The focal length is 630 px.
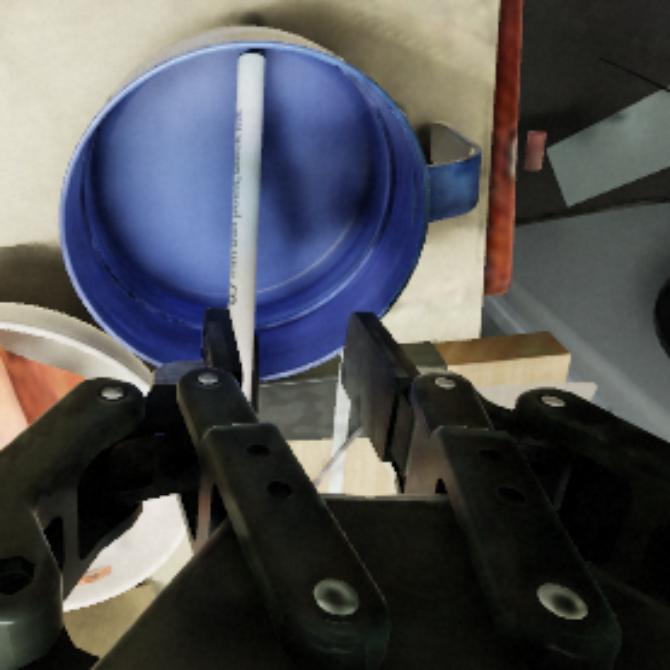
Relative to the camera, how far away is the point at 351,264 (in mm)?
230

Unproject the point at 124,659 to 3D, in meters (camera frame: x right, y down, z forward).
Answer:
(-0.024, 0.035, 0.068)

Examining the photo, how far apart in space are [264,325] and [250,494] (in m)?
0.15

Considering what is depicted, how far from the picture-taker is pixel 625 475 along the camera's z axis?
0.12 meters

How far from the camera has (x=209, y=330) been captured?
0.14 m

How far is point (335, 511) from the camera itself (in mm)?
97

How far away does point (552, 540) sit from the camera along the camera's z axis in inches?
3.53

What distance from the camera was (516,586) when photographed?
0.08 metres

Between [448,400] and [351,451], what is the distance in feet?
0.51

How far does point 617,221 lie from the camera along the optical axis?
1.31 metres

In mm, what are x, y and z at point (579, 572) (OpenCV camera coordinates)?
(26, 27, 85)

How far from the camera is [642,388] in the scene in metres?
0.89
